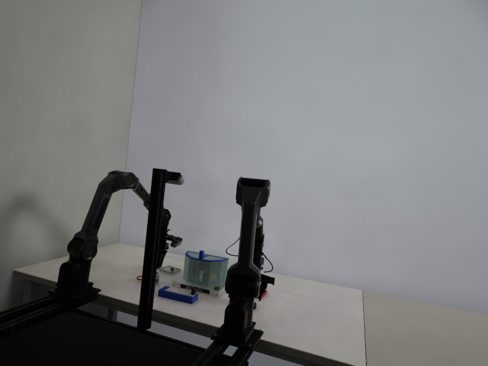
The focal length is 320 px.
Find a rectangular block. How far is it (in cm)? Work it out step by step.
Location: (164, 293)
Endpoints: (158, 294), (198, 295)
Size in pixels = sqrt((198 - 158)^2 + (295 - 294)^2) = 40 px
Real size ≈ 15.1 cm
Distance = focal length * real size / size in pixels = 320 * 15.1 / 40 = 120.8 cm
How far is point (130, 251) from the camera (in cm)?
179.5
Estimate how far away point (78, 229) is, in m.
1.656
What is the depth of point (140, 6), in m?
1.926
